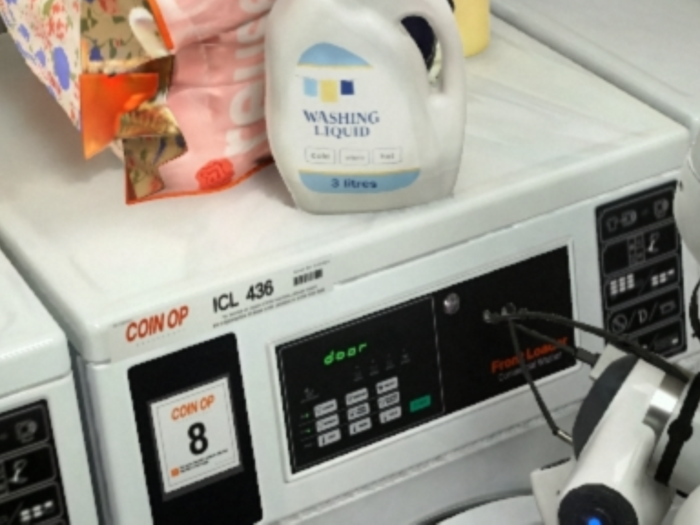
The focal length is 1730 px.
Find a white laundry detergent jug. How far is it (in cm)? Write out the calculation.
Pixel: (349, 68)
Edges: (266, 70), (464, 70)
Size in pixels = 464 − 266 = 198 px
Physical size ≈ 18.7 cm
Depth = focal length × physical size ÷ size in pixels = 1730 × 18.7 ÷ 198 = 163.4 cm
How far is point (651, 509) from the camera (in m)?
1.45
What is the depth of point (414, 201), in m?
1.64
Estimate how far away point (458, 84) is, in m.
1.62
